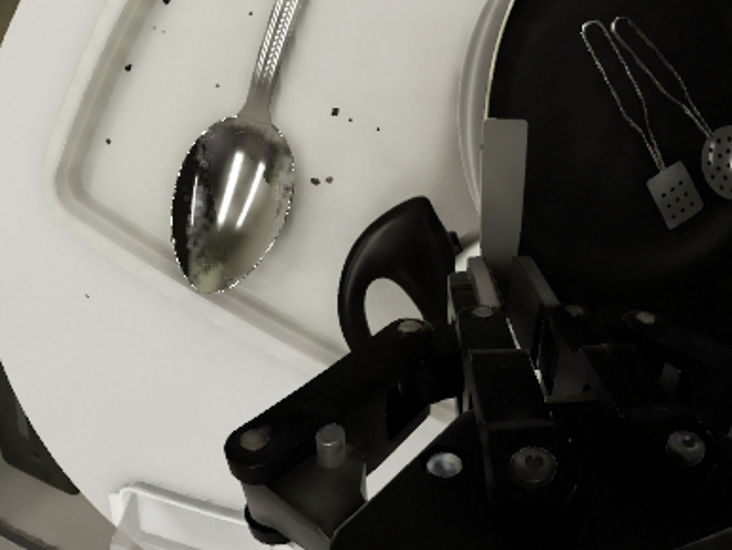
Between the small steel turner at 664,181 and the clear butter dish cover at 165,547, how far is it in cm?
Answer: 46.5
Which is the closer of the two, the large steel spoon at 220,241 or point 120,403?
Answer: large steel spoon at 220,241
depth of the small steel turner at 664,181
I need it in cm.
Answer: 26.6
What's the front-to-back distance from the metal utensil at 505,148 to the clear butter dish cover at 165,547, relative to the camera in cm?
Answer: 21.0
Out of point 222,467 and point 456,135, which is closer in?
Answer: point 456,135
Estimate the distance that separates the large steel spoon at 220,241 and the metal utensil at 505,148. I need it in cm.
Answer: 18.9
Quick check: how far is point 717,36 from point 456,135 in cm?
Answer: 18.7
